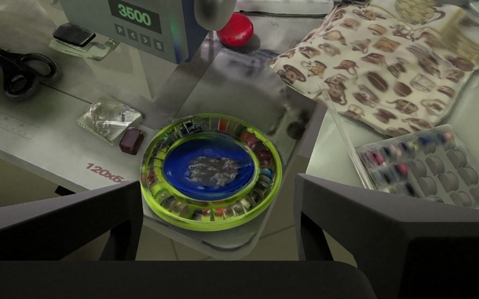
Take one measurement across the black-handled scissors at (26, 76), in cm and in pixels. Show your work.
True span ~ 7.4 cm
Edge pixels: (2, 72), (54, 81)
Span in the image = sqrt((54 - 2)**2 + (81 - 72)**2) = 53 px
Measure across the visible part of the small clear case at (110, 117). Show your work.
True span ~ 5.5 cm
Edge pixels: (99, 136), (120, 101)
Span in the image = sqrt((120 - 99)**2 + (136 - 101)**2) = 41 px
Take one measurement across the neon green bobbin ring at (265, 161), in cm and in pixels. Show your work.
True span ~ 16.3 cm
Edge pixels: (139, 172), (282, 172)
Span in the image = 282 - 139 = 143 px
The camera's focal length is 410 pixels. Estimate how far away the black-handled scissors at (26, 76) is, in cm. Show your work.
Distance from the camera = focal length * true span / span in the image = 410 * 7.4 / 53 = 57.2 cm
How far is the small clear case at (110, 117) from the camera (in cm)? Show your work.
Distance from the camera = focal length * true span / span in the image = 410 * 5.5 / 41 = 55.0 cm
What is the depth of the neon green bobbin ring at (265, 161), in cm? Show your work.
Distance from the camera = focal length * true span / span in the image = 410 * 16.3 / 143 = 46.7 cm
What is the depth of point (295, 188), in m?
0.126
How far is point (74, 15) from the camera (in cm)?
44.9
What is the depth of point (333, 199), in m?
0.082
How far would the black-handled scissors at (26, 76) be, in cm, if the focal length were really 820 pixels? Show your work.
Distance from the camera = focal length * true span / span in the image = 820 * 7.4 / 53 = 114.5 cm
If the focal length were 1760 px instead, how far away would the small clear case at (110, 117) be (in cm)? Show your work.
Distance from the camera = focal length * true span / span in the image = 1760 * 5.5 / 41 = 236.1 cm
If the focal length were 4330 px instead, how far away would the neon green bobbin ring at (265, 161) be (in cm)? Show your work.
Distance from the camera = focal length * true span / span in the image = 4330 * 16.3 / 143 = 493.6 cm
